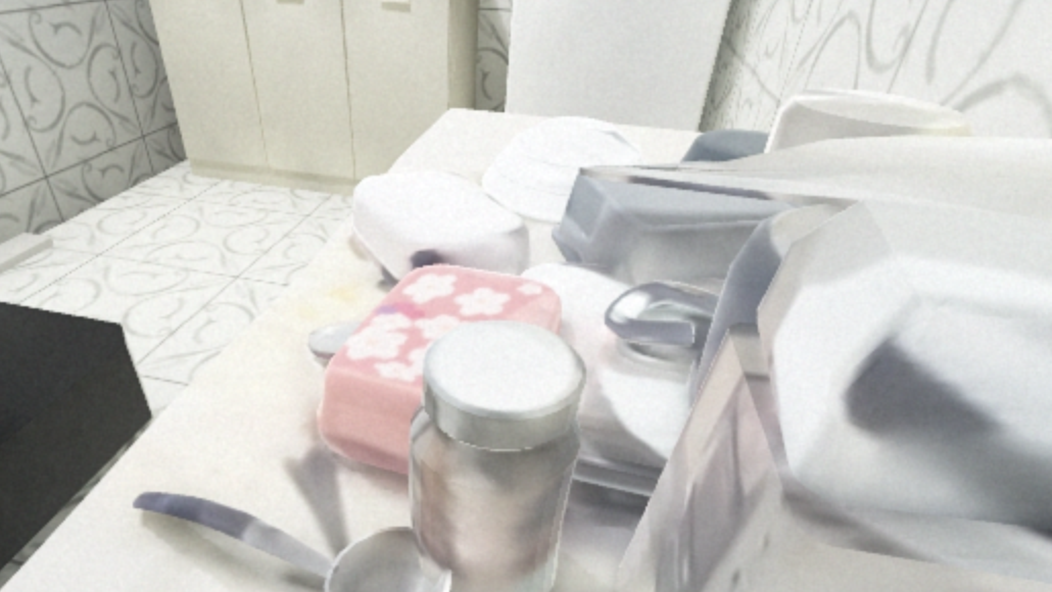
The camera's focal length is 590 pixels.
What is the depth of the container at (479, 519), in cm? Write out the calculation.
Physical size ≈ 6.7 cm
Endpoints: (411, 509), (561, 531)
Size in pixels = √((561 − 411)² + (531 − 509)²) = 152 px
Distance from the camera = focal length × physical size ÷ size in pixels = 590 × 6.7 ÷ 152 = 26.0 cm
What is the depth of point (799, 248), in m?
0.181
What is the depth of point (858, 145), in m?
0.434
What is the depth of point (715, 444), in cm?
19.8
